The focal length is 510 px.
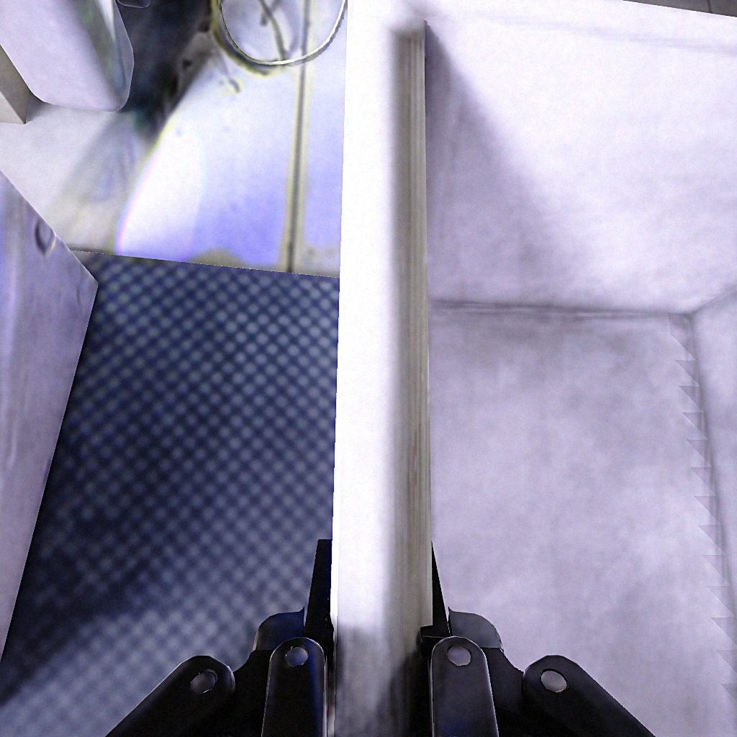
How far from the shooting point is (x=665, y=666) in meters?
0.312

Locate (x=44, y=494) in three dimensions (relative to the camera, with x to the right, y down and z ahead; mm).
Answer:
(-303, 118, 475)

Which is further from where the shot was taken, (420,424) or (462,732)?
(420,424)

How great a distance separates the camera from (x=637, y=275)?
319 mm

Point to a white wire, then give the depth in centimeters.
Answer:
(309, 54), 64.2 centimeters

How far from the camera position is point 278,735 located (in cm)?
9.3

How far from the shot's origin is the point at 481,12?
0.166m

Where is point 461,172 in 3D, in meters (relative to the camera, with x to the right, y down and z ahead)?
(0.042, -0.088, 0.229)

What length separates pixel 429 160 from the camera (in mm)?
221

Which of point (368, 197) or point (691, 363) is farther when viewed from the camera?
point (691, 363)

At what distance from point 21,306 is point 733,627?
543mm

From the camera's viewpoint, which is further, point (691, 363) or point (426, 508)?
point (691, 363)

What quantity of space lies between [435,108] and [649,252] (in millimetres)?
172

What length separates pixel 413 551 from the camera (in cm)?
12.3

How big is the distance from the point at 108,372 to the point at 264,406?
0.158m

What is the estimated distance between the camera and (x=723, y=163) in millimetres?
226

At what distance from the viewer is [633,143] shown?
0.214m

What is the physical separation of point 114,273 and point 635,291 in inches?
19.18
